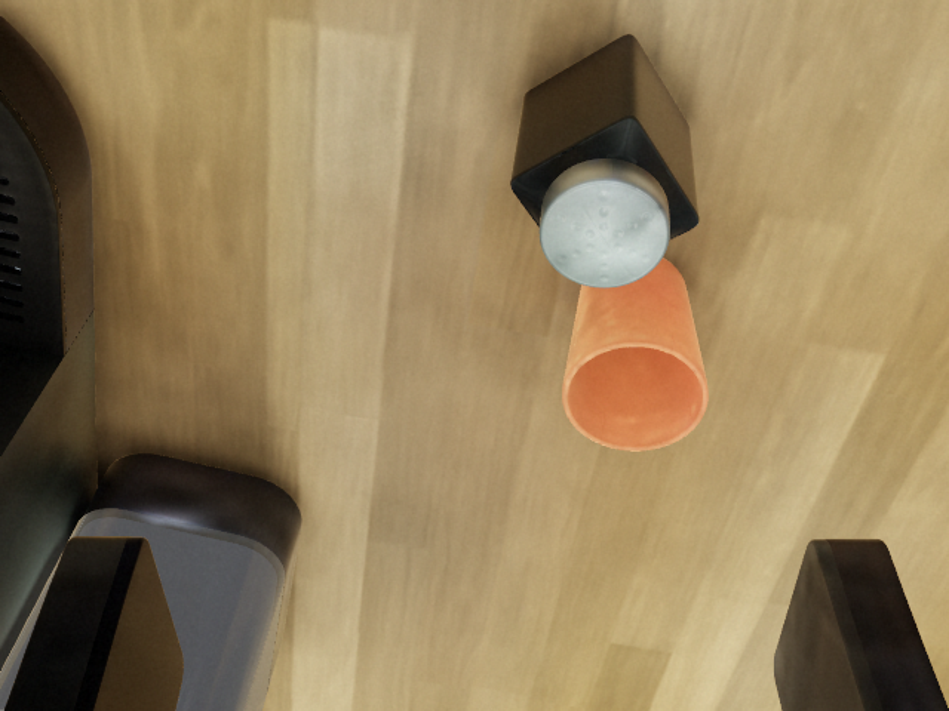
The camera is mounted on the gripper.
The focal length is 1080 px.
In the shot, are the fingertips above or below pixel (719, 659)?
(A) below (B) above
B

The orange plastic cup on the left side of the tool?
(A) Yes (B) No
B

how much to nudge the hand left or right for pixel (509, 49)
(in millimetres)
9 mm right

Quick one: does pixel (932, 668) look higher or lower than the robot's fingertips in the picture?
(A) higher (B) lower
B

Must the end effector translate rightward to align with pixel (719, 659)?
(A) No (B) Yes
B

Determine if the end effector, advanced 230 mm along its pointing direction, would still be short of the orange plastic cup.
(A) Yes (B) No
B

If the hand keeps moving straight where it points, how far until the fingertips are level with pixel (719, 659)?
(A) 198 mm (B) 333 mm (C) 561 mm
A

